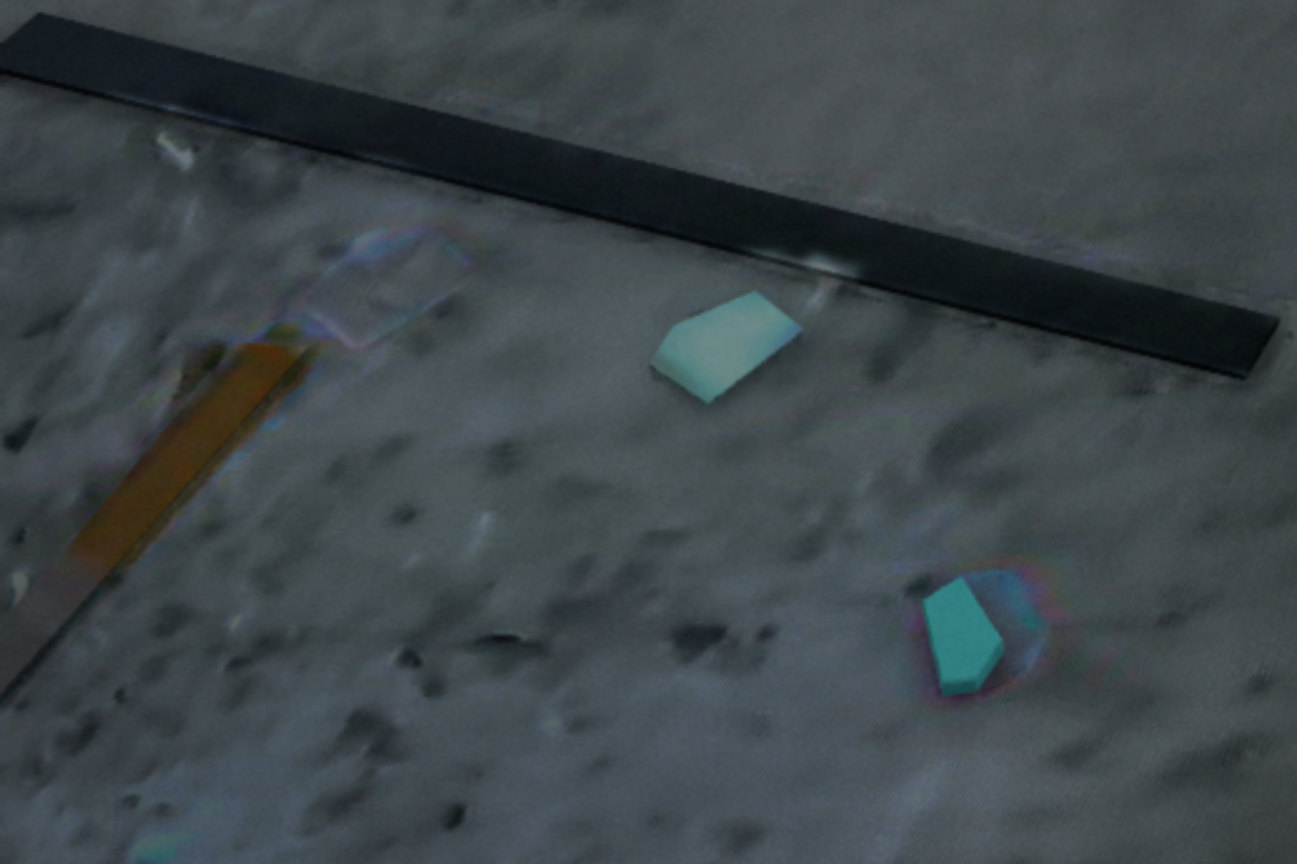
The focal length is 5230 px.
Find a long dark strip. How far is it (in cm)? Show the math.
Position in the image: (301, 121)
Endpoints: (8, 39), (1264, 349)
Size in the image = √((1264 - 8)² + (349 - 39)²) = 1294 px
True size ≈ 59.7 cm
Distance from the camera = focal length · true size / size in the image = 5230 · 59.7 / 1294 = 241.3 cm
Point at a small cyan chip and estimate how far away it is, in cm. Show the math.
Position in the image: (962, 617)
Endpoints: (930, 643), (993, 627)
Size in the image = √((993 - 930)² + (643 - 627)²) = 65 px
True size ≈ 2.7 cm
Distance from the camera = focal length · true size / size in the image = 5230 · 2.7 / 65 = 217.2 cm
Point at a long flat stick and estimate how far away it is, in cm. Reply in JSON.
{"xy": [78, 574], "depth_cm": 218.2}
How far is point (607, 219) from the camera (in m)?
2.312
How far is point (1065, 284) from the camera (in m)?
2.276
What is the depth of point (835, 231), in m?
2.301
